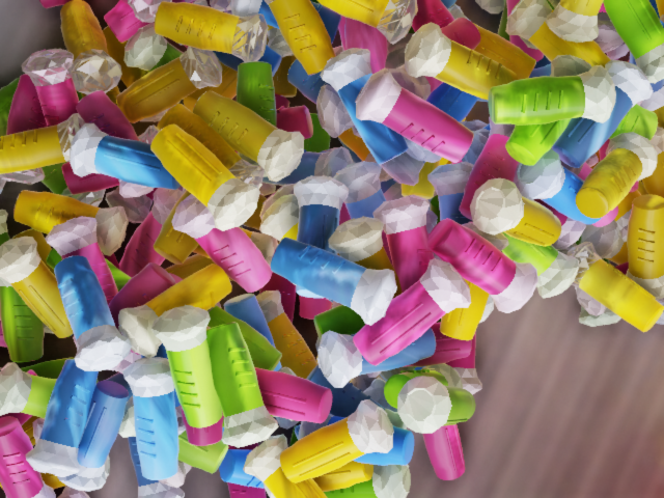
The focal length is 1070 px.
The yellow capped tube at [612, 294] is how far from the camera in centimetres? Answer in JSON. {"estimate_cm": 54.1}
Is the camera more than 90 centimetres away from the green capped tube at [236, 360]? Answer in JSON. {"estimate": false}
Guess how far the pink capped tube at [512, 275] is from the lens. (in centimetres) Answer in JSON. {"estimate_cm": 49.0}
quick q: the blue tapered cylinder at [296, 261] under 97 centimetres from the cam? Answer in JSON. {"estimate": true}
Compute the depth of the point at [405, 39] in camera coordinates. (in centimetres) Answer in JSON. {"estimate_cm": 54.0}
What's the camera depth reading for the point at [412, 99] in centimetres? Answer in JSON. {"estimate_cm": 48.6}
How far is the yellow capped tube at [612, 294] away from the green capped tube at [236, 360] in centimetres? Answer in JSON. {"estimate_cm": 19.7}
